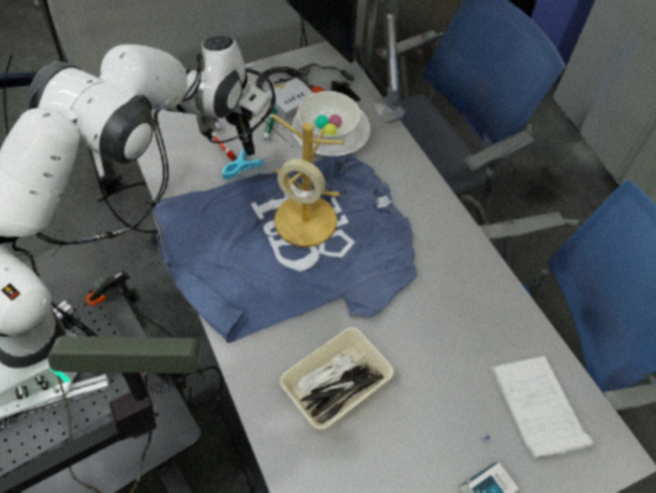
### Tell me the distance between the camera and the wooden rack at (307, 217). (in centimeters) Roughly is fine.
163

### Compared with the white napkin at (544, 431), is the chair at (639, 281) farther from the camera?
Yep

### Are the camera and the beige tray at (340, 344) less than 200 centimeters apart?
Yep

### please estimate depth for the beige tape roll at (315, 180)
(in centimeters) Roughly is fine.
145

